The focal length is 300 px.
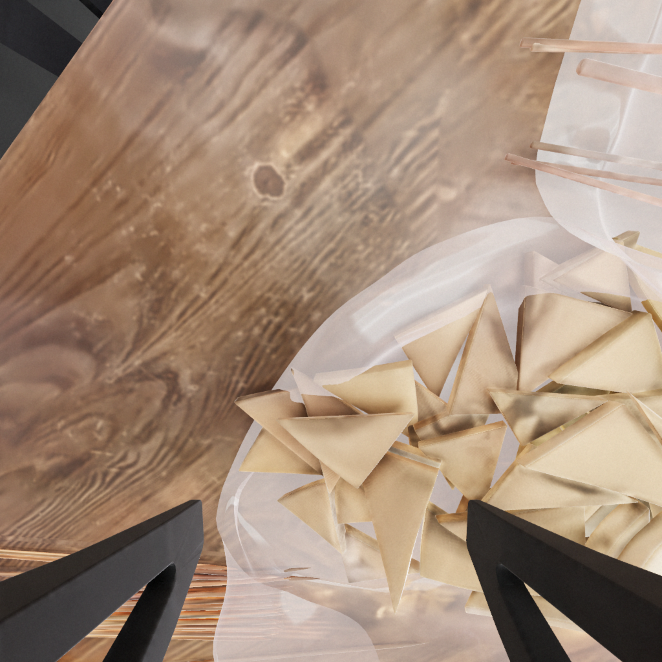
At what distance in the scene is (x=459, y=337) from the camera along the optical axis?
14.0 cm

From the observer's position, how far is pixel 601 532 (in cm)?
10.5

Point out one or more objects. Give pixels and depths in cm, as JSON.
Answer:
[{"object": "beige triangular block", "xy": [350, 453], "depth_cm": 13.4}, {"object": "wooden skewer", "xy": [650, 85], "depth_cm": 6.0}]

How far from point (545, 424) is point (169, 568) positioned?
0.140 m

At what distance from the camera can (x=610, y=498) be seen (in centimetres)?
11.1

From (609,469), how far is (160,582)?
14.8 centimetres

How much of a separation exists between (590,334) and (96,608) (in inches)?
6.76

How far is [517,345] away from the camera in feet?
0.449

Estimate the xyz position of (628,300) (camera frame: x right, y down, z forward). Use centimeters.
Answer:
(12.2, -1.3, 12.3)

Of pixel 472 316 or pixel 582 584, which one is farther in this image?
pixel 472 316

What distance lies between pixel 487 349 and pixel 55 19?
0.873 meters

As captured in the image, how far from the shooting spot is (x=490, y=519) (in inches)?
2.78

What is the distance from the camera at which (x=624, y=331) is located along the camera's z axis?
0.119m

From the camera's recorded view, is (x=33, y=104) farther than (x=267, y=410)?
Yes

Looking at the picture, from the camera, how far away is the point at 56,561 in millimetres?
47

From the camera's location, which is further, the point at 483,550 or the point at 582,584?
the point at 483,550

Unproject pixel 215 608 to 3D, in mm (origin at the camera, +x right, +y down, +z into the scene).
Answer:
(-78, 187, 201)

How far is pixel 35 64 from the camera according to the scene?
0.543 m
